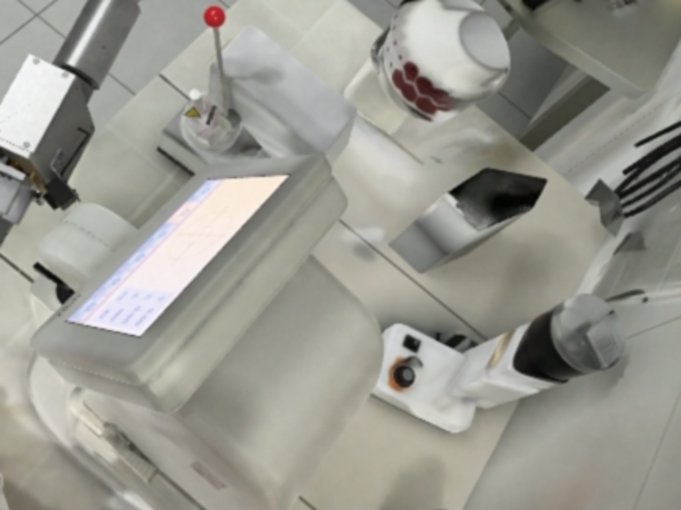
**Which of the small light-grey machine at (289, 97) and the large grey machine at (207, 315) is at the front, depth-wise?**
The large grey machine

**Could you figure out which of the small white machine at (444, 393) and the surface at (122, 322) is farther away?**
The small white machine at (444, 393)

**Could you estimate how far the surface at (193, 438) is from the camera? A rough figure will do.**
~21 inches

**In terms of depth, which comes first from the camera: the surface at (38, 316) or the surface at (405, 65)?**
The surface at (38, 316)

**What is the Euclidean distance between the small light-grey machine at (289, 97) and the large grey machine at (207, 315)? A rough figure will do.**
~16 inches

